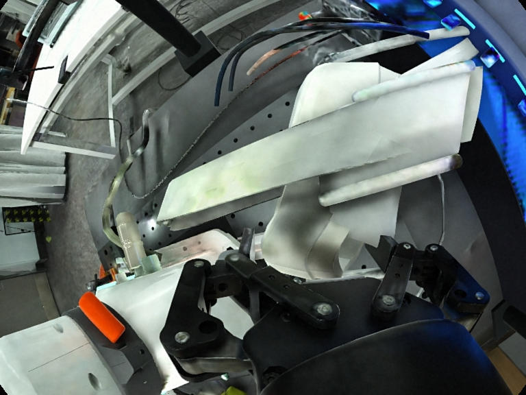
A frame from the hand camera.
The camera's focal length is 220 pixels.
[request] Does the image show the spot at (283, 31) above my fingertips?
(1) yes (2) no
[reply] (1) yes
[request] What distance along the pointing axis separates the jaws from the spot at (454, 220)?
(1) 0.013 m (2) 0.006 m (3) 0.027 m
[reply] (3) 0.027 m
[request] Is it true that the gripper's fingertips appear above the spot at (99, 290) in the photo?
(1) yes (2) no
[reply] (1) yes
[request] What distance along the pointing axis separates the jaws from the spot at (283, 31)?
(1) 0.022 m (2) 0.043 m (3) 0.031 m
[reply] (2) 0.043 m
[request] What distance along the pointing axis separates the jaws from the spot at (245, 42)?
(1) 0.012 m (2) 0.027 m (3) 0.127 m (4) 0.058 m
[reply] (4) 0.058 m
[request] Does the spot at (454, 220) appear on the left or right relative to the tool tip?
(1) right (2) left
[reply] (1) right
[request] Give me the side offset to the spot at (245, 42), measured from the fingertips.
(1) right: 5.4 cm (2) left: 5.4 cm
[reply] (2) left: 5.4 cm
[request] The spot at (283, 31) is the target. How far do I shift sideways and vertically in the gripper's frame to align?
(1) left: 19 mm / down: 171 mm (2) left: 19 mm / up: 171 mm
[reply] (2) left: 19 mm / up: 171 mm
